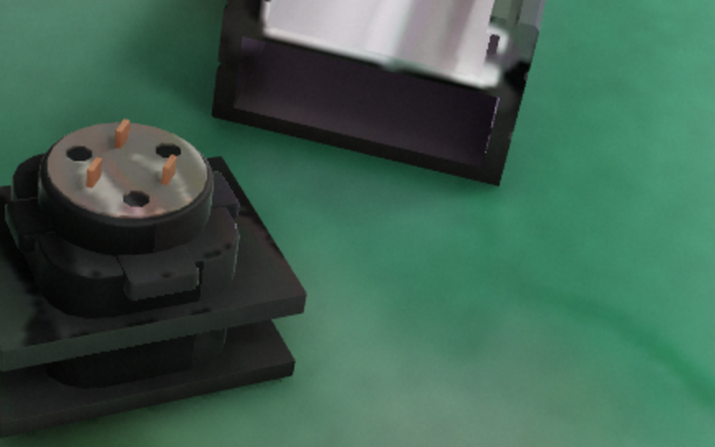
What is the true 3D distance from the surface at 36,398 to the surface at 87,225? 31mm
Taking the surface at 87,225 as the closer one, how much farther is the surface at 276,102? 90mm
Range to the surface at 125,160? 247mm
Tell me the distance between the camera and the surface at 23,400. 245mm
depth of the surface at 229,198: 255mm
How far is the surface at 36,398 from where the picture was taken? 245mm
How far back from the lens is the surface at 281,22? 311mm
